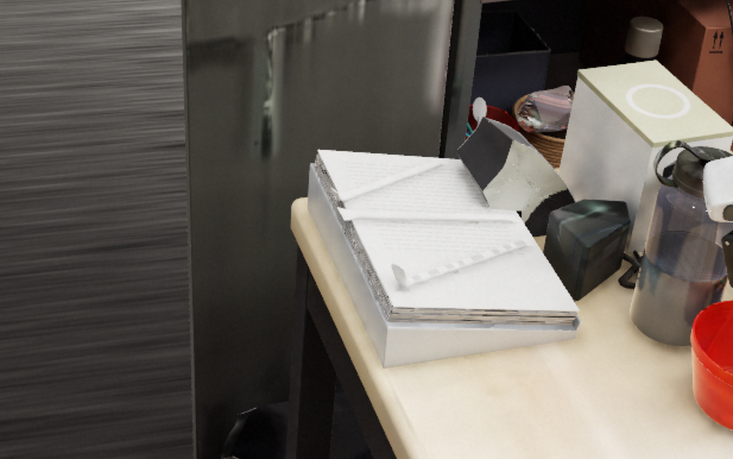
What's the distance from my viewpoint to the plastic bag located at x=554, y=106 (m)?
2.10 metres from the camera.
What's the distance from my viewpoint to point x=534, y=127 (m)?
2.09 metres from the camera.
What's the distance from my viewpoint to the thin white strip located at x=412, y=170 (m)?
1.60 metres from the camera.
What's the distance from my viewpoint to point x=462, y=231 (m)?
1.53 metres from the camera.
What's the distance from my viewpoint to point x=172, y=290 (m)?
3.19 metres from the camera.
